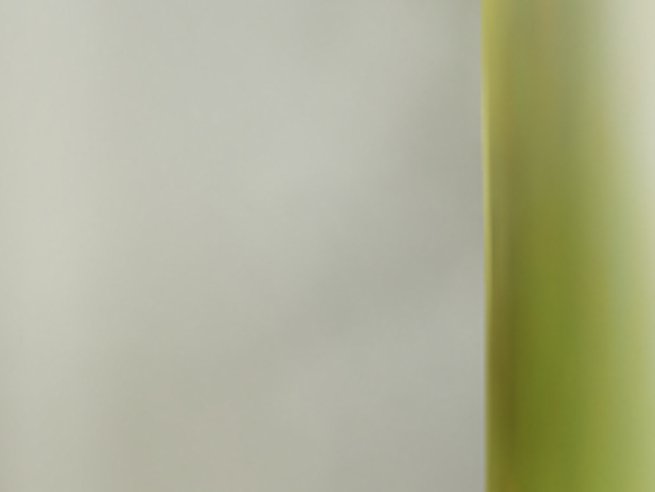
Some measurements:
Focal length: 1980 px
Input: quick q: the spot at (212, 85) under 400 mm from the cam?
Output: yes
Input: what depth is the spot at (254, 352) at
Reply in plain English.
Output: The z-distance from the camera to the spot at (254, 352) is 226 mm.
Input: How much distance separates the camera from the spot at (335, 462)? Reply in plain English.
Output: Measured from the camera, the spot at (335, 462) is 232 mm away.
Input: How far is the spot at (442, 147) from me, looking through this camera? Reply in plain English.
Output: From the look of it, the spot at (442, 147) is 246 mm from the camera.
